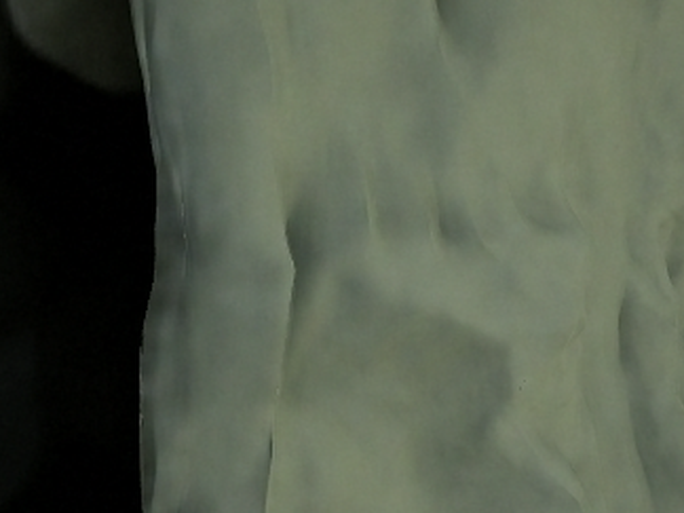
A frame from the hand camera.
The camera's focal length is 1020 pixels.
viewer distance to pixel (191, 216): 6.2 inches
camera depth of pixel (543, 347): 8.1 inches
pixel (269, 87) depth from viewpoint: 6.2 inches
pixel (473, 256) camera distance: 7.5 inches
